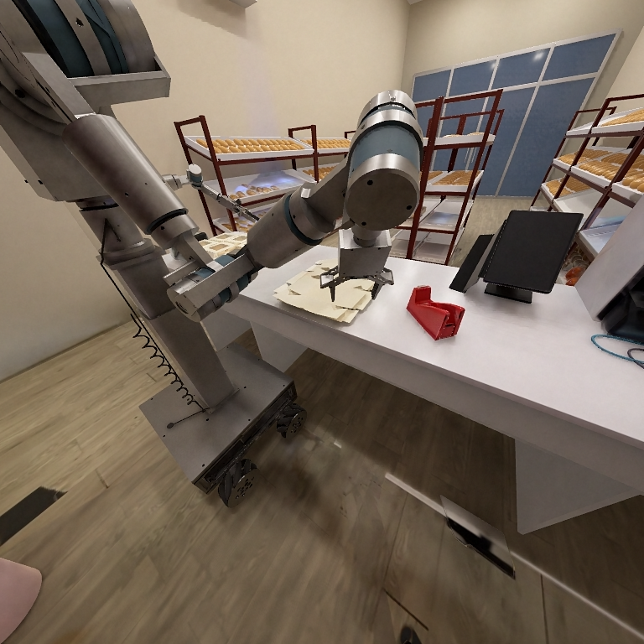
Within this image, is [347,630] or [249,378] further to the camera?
[249,378]

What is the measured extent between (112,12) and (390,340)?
729 mm

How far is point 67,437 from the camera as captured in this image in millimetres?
1337

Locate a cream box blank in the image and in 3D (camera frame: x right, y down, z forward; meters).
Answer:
[309,293], at (-0.050, -0.107, 0.819)

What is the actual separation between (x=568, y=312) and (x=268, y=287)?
3.434 feet

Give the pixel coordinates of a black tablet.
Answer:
(497, 259)

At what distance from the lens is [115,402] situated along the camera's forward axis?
1.518 meters

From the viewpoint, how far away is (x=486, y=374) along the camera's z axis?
20.38 inches

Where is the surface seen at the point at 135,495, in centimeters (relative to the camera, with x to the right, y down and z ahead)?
(-93.5, 87.2, 107.7)

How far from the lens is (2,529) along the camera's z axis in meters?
1.005

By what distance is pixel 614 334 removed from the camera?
0.583 m

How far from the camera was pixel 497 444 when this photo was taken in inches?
45.94

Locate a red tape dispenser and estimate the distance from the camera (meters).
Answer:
(446, 314), 0.564 meters

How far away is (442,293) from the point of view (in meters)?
0.812

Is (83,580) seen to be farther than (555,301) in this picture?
Yes

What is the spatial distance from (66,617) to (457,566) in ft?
4.851

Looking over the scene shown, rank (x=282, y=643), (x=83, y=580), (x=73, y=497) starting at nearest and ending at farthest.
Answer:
(x=282, y=643), (x=83, y=580), (x=73, y=497)

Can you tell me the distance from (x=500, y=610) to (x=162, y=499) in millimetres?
1451

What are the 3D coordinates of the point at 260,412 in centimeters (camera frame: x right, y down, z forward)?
(-29.8, 43.5, 103.9)

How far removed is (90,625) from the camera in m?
0.778
